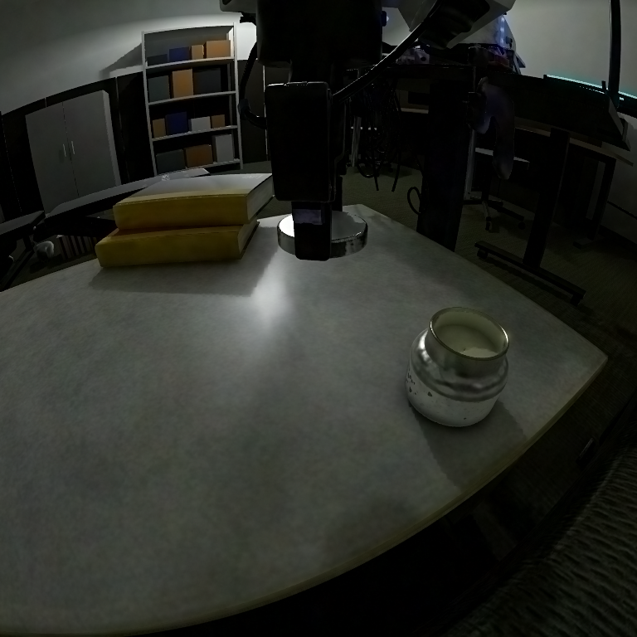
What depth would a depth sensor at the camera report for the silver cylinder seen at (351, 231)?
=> About 20.9 cm.
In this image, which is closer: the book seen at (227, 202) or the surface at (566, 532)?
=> The surface at (566, 532).
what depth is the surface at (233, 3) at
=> About 14.6 cm.
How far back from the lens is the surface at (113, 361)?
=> About 27.7 cm.
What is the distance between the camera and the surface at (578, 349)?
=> About 28.5 cm.
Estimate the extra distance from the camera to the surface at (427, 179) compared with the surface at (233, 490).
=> About 42.7 cm.
